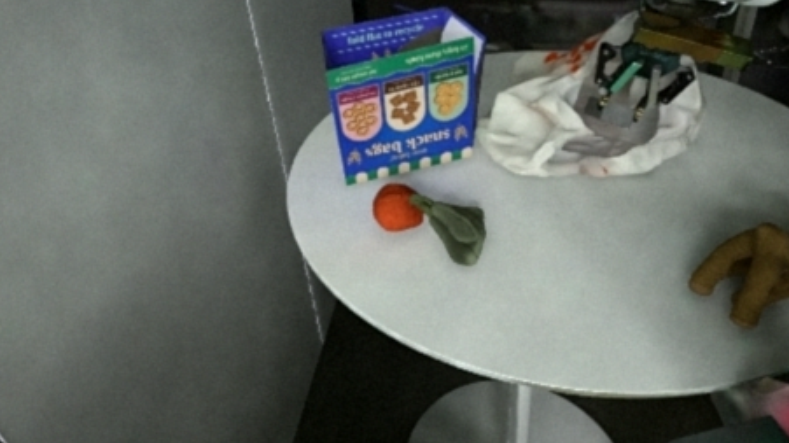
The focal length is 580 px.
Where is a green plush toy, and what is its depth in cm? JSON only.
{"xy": [459, 221], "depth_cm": 82.0}
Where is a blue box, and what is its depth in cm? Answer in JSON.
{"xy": [391, 114], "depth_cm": 94.1}
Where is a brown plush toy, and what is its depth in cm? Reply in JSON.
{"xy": [779, 258], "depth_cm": 65.8}
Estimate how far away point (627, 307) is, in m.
0.719
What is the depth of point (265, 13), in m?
1.495
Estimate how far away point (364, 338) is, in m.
2.073
